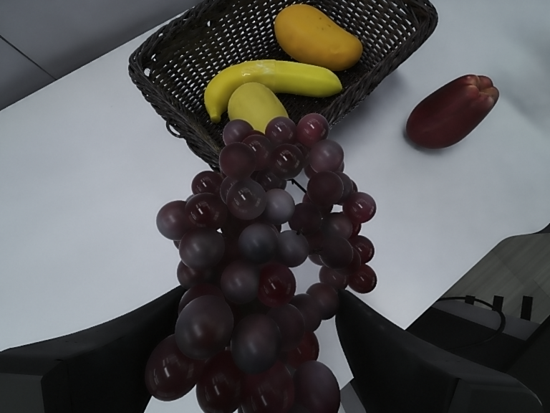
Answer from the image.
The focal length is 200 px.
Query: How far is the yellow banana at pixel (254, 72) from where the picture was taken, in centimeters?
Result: about 24.8 centimeters
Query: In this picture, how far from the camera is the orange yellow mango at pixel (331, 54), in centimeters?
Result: about 26.1 centimeters
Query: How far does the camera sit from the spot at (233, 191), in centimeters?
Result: about 9.0 centimeters
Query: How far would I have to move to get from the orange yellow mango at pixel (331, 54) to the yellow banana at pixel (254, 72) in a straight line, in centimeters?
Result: about 10.4 centimeters
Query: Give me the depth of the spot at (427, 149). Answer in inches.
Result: about 11.3 inches
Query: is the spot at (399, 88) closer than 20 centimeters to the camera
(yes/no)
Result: no
